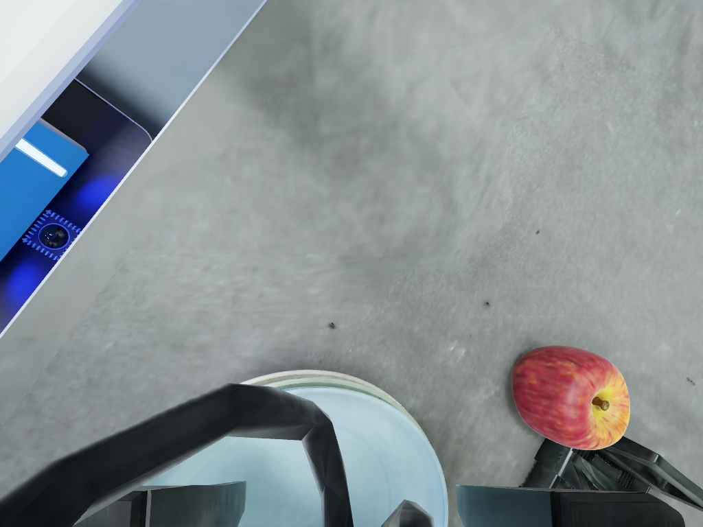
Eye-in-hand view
Q: Is the red apple less than 39 centimeters away from the gripper tips or not?
A: yep
Q: L/R offset to the spot at 621,126 from the tips?
A: right: 22.8 centimeters
Q: How far is the spot at 331,101 laterally from where the fingertips are?
A: left: 1.3 centimeters
Q: Relative to the hand, does the spot at 186,350 fall on the left or right?
A: left
